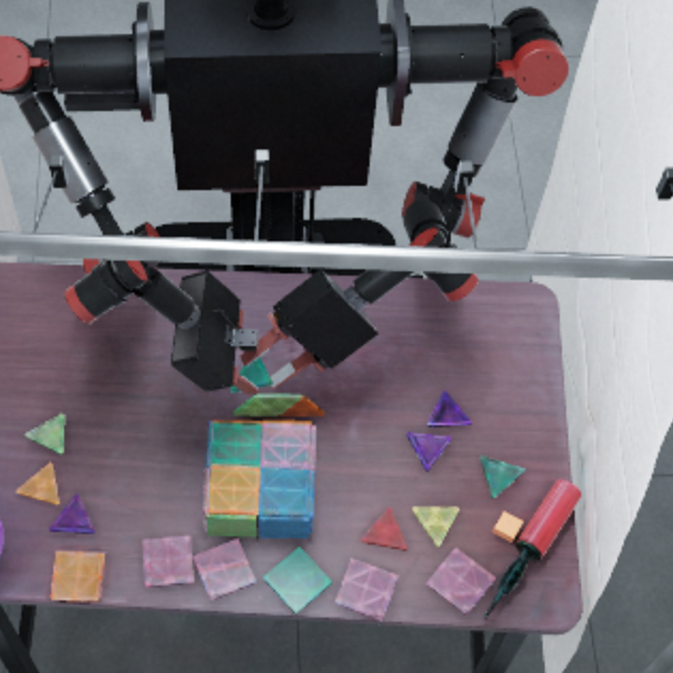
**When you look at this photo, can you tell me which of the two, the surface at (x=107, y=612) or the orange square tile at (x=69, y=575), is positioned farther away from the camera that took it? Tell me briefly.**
The surface at (x=107, y=612) is the farther one.

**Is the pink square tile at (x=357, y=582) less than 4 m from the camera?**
yes

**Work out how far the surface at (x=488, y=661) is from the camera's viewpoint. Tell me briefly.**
2.2 m from the camera.

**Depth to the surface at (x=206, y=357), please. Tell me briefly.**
Its depth is about 1.7 m.

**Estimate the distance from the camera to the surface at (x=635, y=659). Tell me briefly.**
2.7 m or so.

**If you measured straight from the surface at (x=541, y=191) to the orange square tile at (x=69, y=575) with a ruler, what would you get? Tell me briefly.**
I'd say 1.8 m.

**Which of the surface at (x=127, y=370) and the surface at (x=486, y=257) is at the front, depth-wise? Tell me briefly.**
Going with the surface at (x=486, y=257).

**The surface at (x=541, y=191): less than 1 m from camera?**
no

